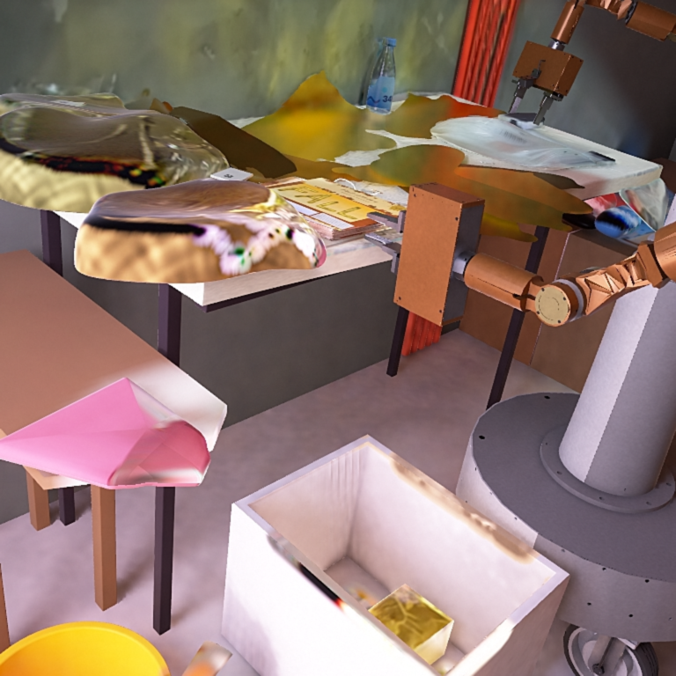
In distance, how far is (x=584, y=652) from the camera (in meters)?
1.373

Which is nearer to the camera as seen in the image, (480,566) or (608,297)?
(608,297)

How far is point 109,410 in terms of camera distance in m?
0.881

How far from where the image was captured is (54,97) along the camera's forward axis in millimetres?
1207

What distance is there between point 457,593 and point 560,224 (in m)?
0.685

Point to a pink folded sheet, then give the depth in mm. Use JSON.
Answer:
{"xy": [126, 444], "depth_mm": 831}

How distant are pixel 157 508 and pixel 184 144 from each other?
58.6cm

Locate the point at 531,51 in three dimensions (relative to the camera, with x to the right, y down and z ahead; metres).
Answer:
(0.450, -0.667, 1.754)

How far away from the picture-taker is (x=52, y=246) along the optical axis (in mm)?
1272

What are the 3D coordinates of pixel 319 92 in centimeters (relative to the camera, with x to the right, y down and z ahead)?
(-3.9, -53.6, 164.8)

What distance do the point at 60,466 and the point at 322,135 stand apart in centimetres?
92.9

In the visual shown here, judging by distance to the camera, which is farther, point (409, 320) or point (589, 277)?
point (409, 320)

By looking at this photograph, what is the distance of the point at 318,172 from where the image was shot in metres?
1.299

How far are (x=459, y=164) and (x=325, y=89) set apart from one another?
16.32 inches

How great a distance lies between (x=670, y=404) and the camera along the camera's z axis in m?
1.272

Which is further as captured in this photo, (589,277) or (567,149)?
(567,149)

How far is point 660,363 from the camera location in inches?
48.58

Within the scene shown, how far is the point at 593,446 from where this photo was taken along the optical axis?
134.5 centimetres
